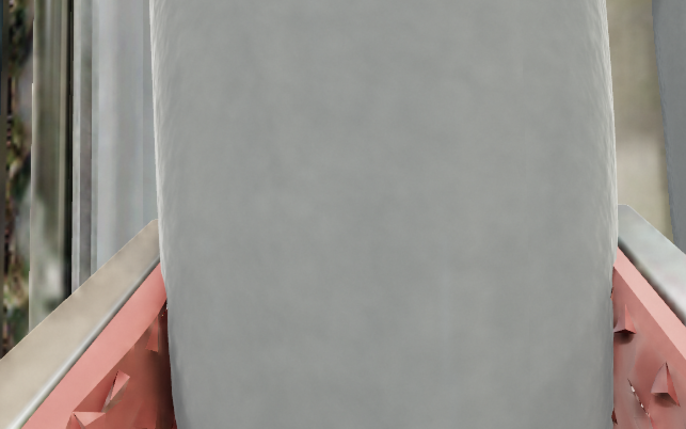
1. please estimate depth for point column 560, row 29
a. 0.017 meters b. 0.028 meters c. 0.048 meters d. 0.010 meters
c
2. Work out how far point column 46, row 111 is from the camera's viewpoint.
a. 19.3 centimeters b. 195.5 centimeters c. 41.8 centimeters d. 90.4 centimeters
a
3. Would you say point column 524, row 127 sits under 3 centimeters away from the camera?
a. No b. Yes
a
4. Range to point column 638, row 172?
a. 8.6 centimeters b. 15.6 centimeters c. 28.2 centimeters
b
